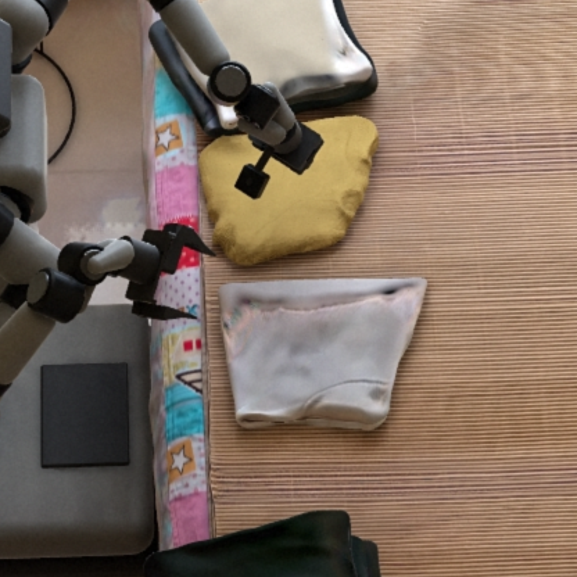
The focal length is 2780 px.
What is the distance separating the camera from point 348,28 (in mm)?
4652

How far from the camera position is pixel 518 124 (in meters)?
4.63

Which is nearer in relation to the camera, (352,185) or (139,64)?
(352,185)

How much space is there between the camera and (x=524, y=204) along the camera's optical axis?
4543mm

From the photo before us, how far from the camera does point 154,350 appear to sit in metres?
4.45

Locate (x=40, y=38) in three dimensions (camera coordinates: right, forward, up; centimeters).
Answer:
(-35.7, 400.4, 36.0)

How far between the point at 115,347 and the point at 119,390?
90 mm

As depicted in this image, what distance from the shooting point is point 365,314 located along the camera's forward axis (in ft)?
14.40

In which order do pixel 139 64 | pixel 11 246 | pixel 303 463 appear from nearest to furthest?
pixel 11 246 → pixel 303 463 → pixel 139 64

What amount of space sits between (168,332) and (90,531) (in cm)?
41.1

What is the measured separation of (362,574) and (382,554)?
0.355 feet

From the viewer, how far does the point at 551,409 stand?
4.35 m

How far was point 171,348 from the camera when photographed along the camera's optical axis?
4.41 metres

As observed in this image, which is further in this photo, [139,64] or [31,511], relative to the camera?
[139,64]

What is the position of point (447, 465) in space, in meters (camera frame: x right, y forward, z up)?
(0.247, 4.308, -0.275)

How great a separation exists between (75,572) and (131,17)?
1.24 metres

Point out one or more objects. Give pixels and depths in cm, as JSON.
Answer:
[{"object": "light grey folded garment", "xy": [297, 348], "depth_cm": 435.9}, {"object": "dark slate-blue folded garment", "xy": [205, 118], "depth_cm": 455.4}]

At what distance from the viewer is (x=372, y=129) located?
4575mm
